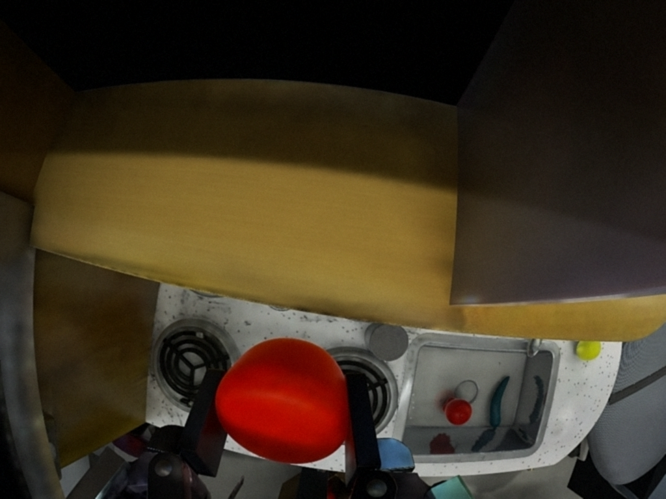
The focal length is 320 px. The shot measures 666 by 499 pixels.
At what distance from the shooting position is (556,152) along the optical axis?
7.2 cm

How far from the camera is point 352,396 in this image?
93 mm

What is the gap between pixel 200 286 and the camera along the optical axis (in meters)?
0.154

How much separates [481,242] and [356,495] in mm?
105

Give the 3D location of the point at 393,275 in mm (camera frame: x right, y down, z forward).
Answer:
(30, 13, 154)

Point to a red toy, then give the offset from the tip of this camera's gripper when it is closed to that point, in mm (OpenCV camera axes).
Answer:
[276,394], offset (1, -10, -28)

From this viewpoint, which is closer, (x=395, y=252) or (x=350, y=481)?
(x=350, y=481)

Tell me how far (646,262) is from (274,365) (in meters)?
0.097

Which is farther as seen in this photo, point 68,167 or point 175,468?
point 68,167

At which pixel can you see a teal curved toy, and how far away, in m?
(496, 416), 0.404 m

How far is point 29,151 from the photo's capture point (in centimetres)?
15.4

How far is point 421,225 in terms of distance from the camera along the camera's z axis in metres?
0.159

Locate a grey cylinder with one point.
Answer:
(375, 335)

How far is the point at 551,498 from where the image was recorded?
30.78 inches

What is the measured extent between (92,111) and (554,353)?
61.4cm

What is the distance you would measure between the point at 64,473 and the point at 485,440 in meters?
1.685

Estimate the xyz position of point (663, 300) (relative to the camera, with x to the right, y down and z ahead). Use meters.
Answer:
(0.260, 0.040, 0.147)

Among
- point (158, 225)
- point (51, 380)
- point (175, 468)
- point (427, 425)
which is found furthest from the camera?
point (427, 425)

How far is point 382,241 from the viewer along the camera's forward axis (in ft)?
0.516

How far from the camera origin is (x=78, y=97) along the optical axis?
0.598ft
